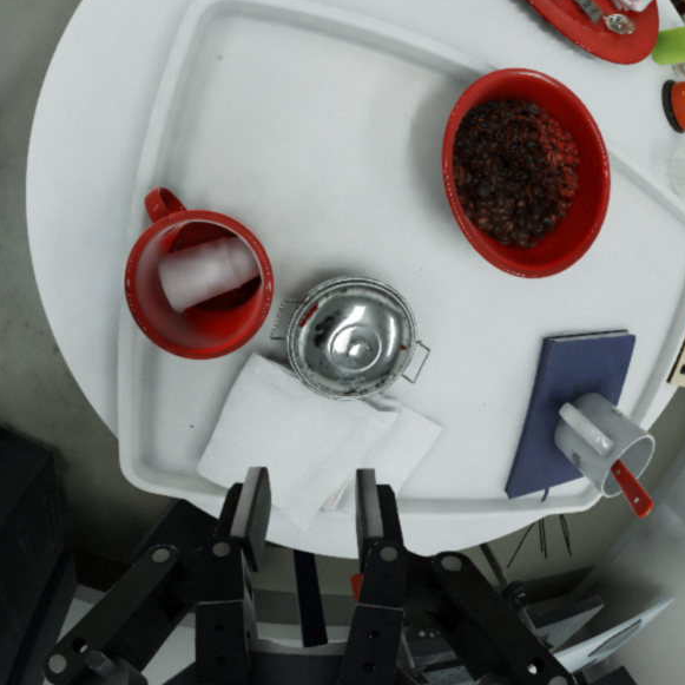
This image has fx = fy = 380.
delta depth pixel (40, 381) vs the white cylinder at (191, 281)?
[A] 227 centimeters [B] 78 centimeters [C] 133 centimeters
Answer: B
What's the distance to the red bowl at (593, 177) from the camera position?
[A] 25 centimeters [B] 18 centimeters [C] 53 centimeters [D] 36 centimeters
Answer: A
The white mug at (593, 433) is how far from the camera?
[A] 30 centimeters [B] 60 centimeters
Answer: A
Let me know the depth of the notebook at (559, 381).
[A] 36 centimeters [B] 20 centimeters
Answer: A
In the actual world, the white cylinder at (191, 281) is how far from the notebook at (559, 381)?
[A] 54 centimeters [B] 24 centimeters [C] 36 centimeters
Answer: C
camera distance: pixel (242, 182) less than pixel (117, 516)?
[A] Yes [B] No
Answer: A
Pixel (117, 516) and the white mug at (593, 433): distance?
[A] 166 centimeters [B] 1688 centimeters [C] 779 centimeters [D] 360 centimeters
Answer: A
